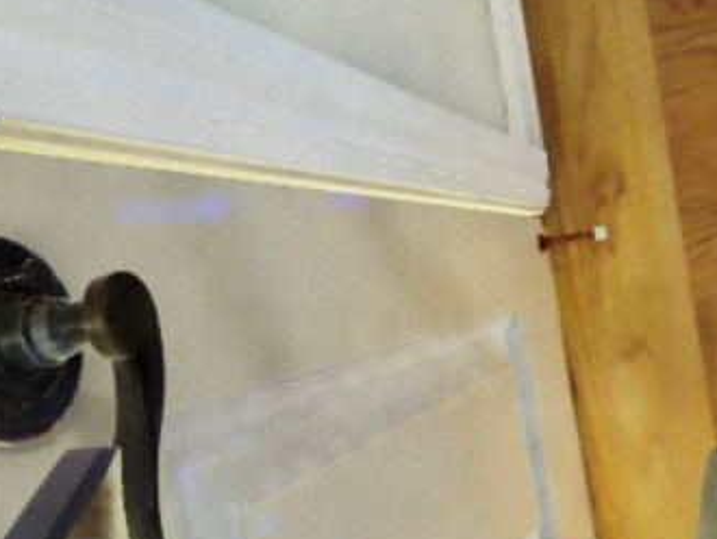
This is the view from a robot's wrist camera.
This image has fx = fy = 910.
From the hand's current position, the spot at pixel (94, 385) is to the left.
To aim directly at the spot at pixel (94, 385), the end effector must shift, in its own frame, down.
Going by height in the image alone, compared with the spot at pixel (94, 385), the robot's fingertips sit lower.
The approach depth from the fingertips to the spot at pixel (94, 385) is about 0.171 meters.
